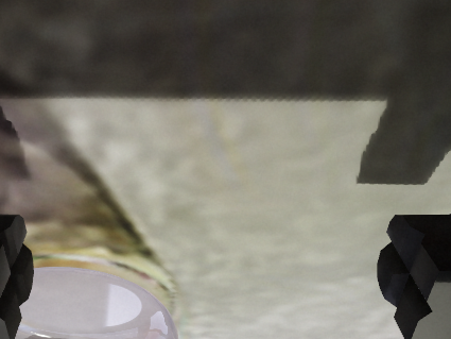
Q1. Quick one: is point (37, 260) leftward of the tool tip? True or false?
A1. True

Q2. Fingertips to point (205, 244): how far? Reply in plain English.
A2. From the end effector fingertips to point (205, 244) it is 2.8 centimeters.

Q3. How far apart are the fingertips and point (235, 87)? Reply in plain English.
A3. From the end effector fingertips to point (235, 87) it is 2.9 centimeters.

